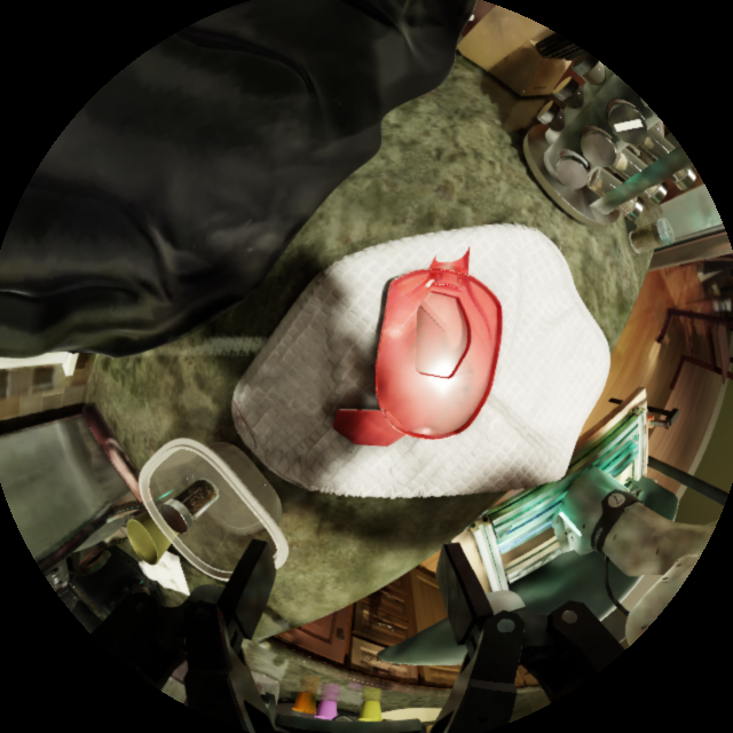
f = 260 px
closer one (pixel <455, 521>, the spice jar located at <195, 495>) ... The spice jar located at <195, 495>.
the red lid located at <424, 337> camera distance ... 26.8 centimetres.
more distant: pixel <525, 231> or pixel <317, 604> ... Pixel <317, 604>.
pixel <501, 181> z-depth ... 26.4 centimetres.
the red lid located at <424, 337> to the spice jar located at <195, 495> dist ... 33.7 centimetres.
